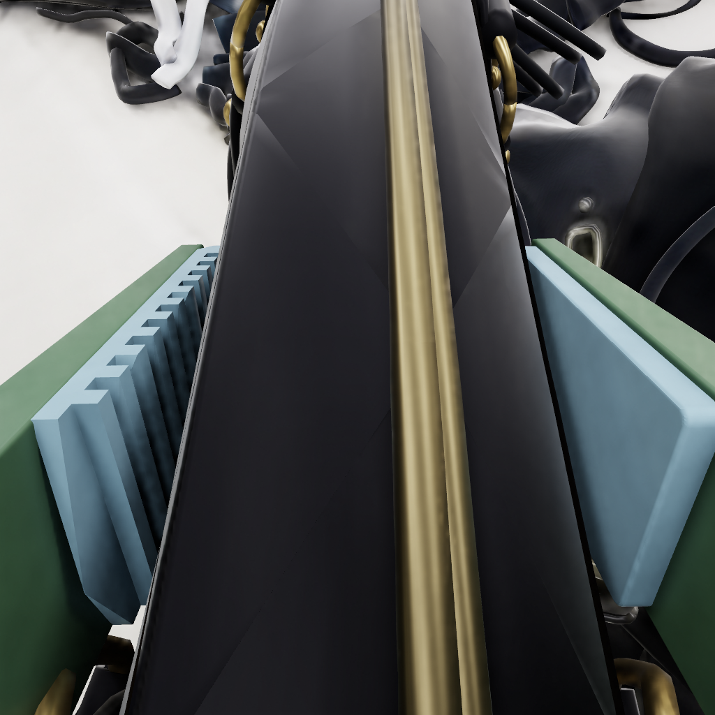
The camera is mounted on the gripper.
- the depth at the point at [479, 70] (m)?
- It's roughly 0.086m from the lens.
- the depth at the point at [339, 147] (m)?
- It's roughly 0.056m from the lens.
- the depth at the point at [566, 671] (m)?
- It's roughly 0.038m from the lens.
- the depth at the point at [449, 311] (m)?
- It's roughly 0.046m from the lens.
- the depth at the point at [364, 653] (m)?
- It's roughly 0.032m from the lens.
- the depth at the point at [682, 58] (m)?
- It's roughly 0.489m from the lens.
